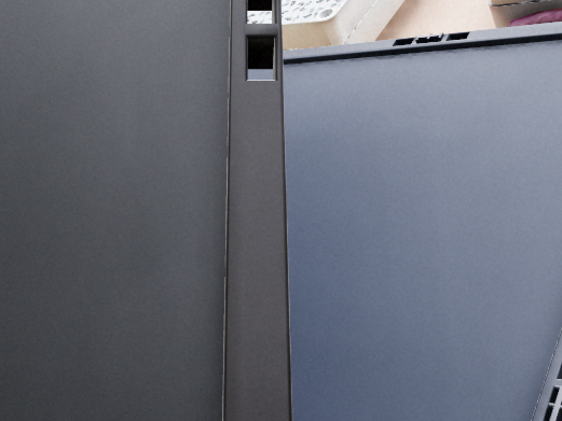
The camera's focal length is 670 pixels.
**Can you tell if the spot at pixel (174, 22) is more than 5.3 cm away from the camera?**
yes

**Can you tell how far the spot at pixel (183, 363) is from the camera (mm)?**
approx. 94 mm

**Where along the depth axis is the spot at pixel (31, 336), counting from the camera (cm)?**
approx. 9.5 cm

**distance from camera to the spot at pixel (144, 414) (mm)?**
approx. 90 mm

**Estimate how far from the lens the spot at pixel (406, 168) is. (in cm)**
approx. 27.9 cm

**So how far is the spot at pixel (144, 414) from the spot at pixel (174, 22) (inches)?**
approx. 2.9 in

